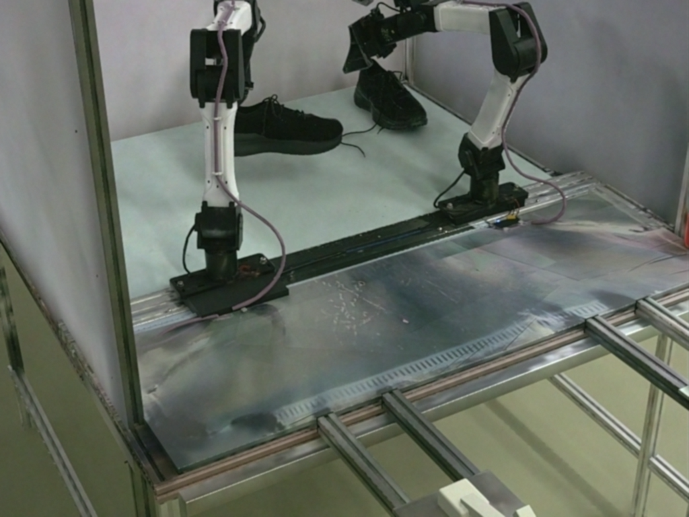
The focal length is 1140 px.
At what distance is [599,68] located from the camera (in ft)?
8.162

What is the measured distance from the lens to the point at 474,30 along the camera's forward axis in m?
2.283

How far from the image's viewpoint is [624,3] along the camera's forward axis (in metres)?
2.366

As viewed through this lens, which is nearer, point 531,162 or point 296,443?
point 296,443

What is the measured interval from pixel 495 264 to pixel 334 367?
0.462 meters

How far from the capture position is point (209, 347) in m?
2.037

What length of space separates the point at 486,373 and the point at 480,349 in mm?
44

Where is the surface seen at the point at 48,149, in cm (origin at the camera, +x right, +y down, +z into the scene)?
(-47.8, -17.6, 184.4)

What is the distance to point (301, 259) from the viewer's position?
2.309 meters

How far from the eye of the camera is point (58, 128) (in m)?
1.736

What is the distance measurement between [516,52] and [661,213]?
523 mm

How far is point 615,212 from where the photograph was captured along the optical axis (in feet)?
8.023

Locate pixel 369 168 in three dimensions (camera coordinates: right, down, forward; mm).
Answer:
(59, -209, 2664)

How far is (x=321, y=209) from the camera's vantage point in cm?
249.7

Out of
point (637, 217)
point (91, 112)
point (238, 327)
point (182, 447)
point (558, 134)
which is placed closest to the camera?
point (91, 112)

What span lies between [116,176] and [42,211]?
627mm

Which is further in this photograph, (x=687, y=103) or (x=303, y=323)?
(x=687, y=103)
